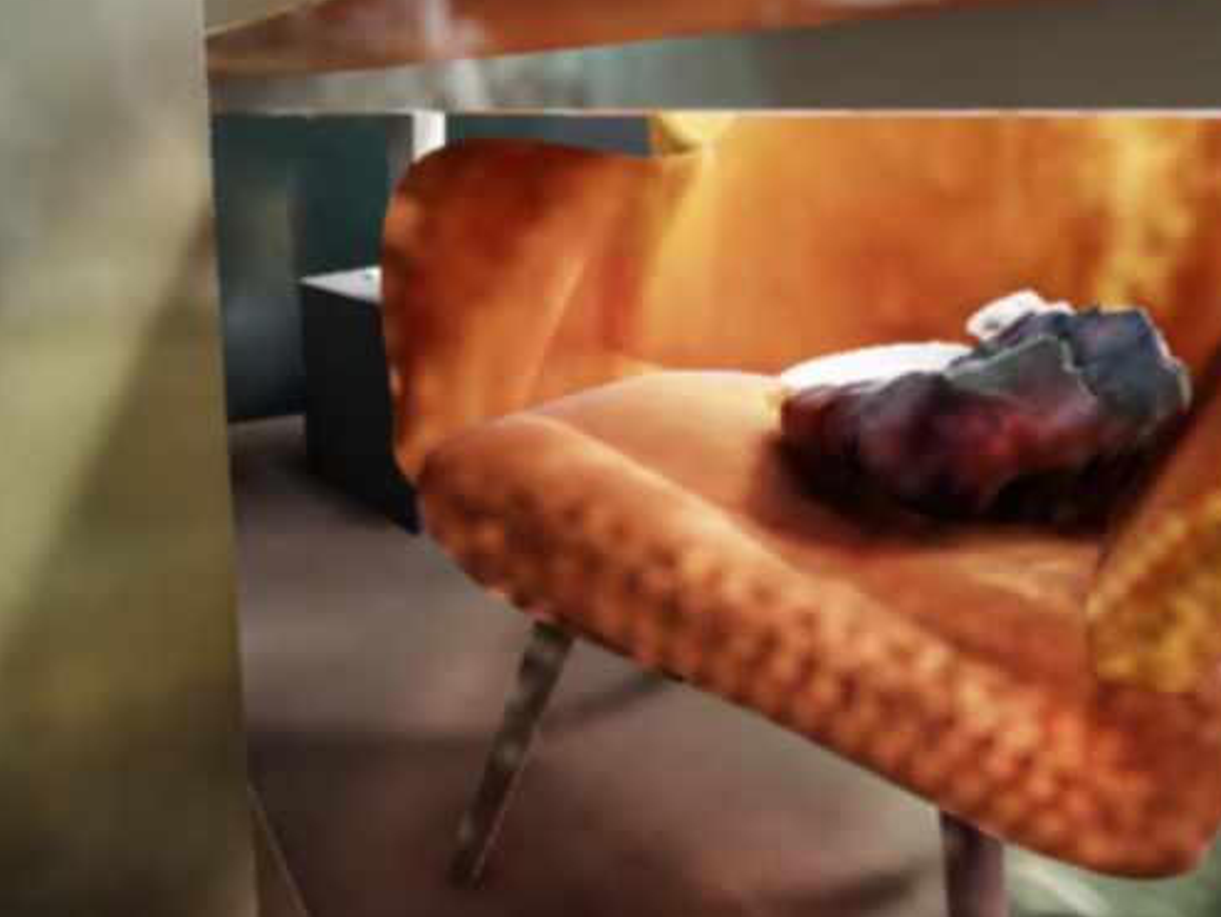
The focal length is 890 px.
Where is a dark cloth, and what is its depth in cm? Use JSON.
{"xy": [1036, 421], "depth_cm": 53.1}
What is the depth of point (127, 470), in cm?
36.7
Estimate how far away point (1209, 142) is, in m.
0.722
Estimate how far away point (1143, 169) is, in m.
0.776
